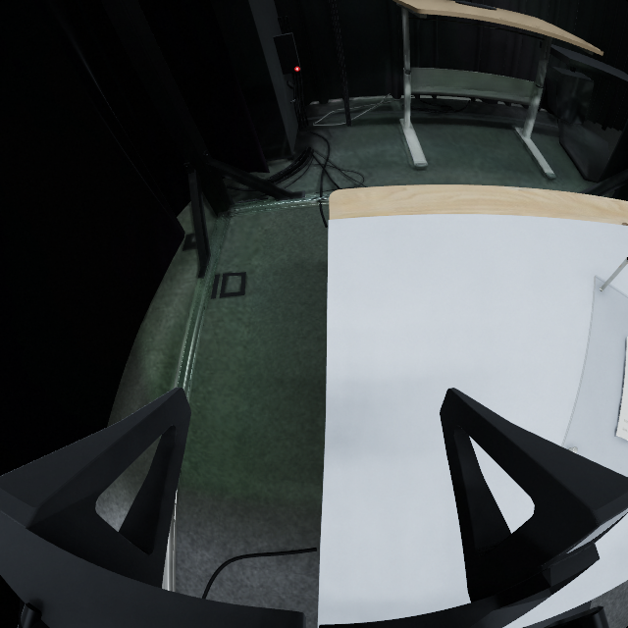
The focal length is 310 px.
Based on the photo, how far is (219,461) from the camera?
2.735 ft

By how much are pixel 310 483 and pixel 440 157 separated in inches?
59.21

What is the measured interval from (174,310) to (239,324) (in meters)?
0.31

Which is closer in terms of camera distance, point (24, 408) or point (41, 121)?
point (41, 121)

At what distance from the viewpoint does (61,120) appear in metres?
0.46

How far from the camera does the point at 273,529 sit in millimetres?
717

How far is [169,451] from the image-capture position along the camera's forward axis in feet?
0.30

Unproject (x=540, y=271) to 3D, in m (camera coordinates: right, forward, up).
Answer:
(0.283, 0.306, 0.053)

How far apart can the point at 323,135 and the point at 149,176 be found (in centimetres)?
104.0

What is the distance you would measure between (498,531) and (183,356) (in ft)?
3.41

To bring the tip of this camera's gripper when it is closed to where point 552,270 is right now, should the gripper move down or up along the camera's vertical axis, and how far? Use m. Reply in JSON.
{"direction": "up", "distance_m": 0.089}

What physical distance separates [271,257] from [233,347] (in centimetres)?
38.1

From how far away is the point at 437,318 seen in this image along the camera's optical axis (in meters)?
0.31

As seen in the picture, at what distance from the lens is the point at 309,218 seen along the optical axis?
1.22 meters

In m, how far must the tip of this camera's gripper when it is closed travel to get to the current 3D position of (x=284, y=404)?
0.82

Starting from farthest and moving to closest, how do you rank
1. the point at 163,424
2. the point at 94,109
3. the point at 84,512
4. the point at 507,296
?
1. the point at 94,109
2. the point at 507,296
3. the point at 163,424
4. the point at 84,512

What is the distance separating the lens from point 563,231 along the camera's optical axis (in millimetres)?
326

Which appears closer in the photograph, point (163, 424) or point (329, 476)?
point (163, 424)

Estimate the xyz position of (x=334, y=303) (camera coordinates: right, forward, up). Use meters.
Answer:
(0.022, 0.335, 0.011)

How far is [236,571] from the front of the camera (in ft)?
2.17

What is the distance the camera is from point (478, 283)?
31.5cm

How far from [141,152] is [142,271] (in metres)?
0.45

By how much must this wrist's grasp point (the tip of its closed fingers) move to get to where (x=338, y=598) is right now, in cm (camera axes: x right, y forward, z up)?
(2.2, 8.5, -22.8)

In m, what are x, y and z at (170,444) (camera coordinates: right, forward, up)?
(-0.051, 0.094, -0.046)

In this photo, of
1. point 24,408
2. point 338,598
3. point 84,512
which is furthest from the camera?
point 24,408

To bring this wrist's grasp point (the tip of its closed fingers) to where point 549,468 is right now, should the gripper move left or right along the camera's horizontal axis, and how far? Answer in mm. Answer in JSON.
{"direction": "right", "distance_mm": 53}

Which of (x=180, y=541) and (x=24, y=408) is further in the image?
(x=180, y=541)
